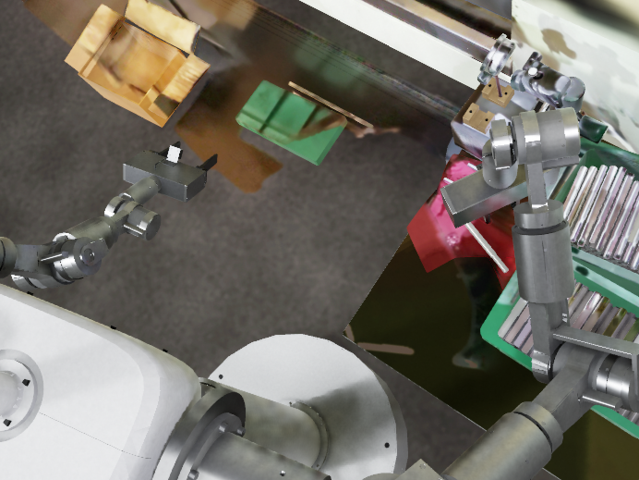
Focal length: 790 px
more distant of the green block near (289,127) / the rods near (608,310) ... The green block.
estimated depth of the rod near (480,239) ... 1.4 m.
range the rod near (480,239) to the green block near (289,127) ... 0.9 m.
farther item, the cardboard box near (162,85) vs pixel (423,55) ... The cardboard box near (162,85).
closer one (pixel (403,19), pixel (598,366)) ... Pixel (598,366).
